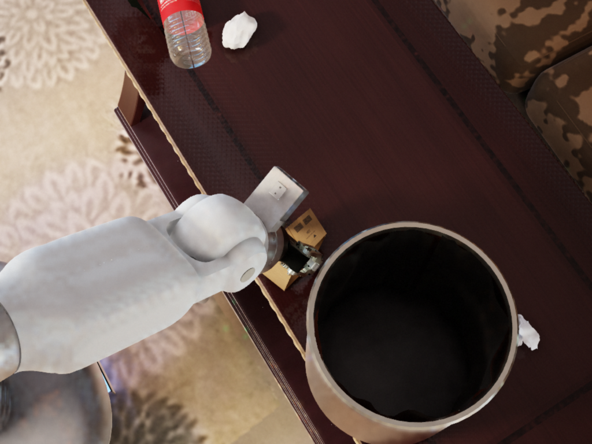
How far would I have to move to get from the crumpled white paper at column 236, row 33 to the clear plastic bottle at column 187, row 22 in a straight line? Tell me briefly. Estimated: 0.07 m.
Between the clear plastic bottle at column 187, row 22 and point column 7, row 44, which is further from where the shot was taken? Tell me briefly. Probably point column 7, row 44.
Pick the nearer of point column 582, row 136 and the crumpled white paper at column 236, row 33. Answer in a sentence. I'd say the crumpled white paper at column 236, row 33.
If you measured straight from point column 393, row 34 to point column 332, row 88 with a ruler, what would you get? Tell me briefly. Straight line: 0.13 m.
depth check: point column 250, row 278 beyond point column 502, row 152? No
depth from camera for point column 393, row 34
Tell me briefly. Depth: 1.28 m.
